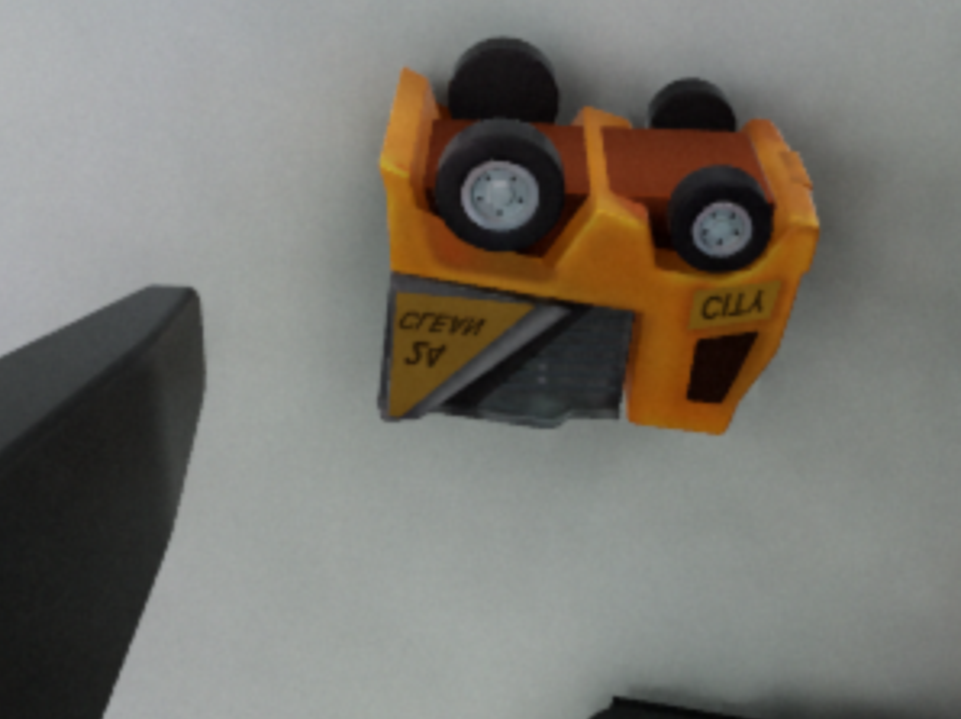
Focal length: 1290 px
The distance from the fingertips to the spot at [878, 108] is two inches.
